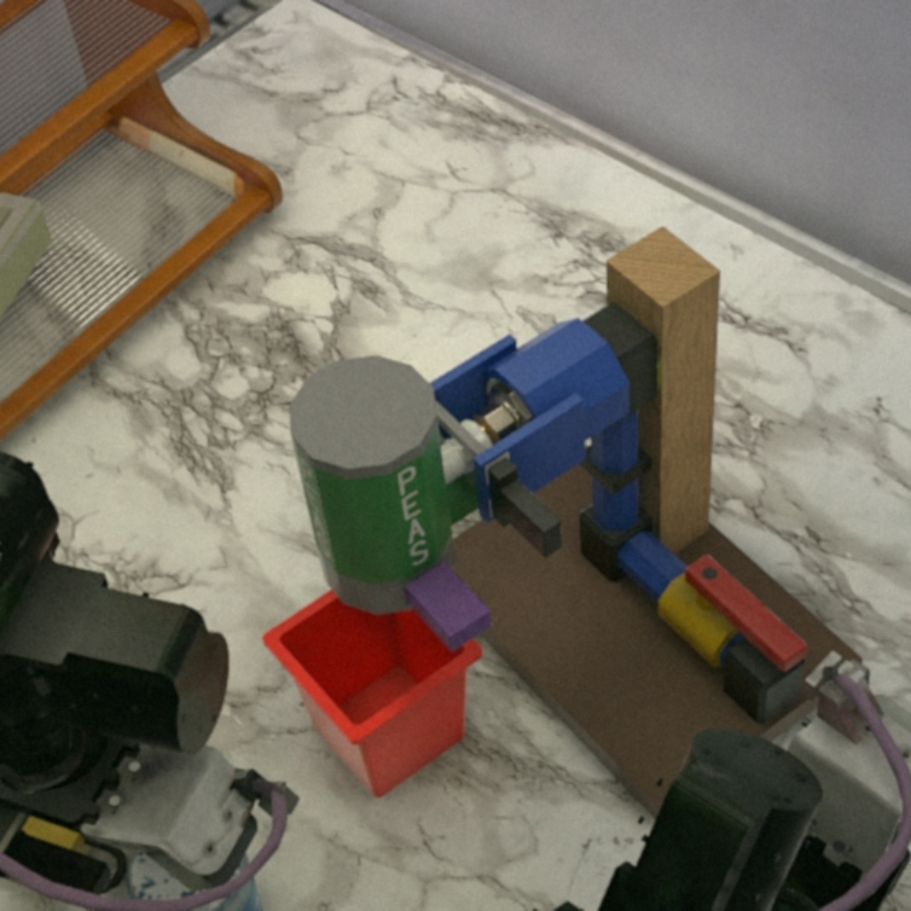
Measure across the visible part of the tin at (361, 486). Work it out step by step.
Physical span ≈ 6.9 cm
Edges: (304, 494), (444, 475)
Apparent span = sqrt((444 - 304)^2 + (494 - 475)^2) = 141 px
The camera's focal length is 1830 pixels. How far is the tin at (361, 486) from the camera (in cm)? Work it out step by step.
Distance from the camera = focal length * physical span / apparent span = 1830 * 6.9 / 141 = 89.6 cm
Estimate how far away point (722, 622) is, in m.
1.043
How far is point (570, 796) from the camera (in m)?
1.047
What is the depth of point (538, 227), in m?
1.348
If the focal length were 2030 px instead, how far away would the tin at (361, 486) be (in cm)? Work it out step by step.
Distance from the camera = focal length * physical span / apparent span = 2030 * 6.9 / 141 = 99.3 cm
